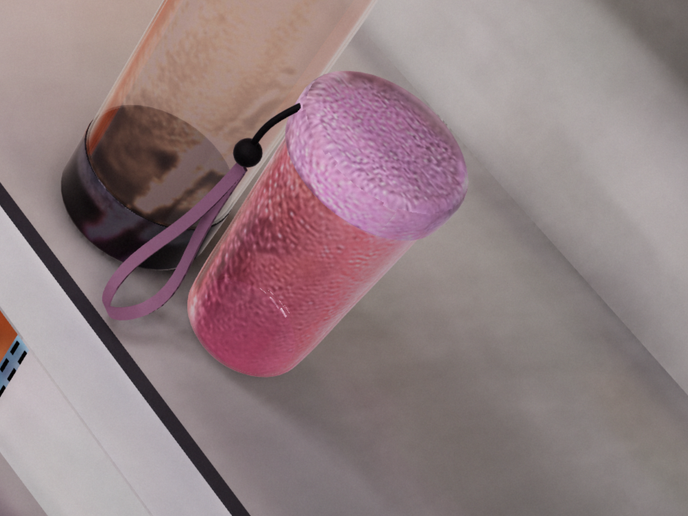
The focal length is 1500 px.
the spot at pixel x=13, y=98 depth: 699 mm.
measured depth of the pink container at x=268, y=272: 613 mm.
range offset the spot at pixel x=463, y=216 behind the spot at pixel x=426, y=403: 110 mm.
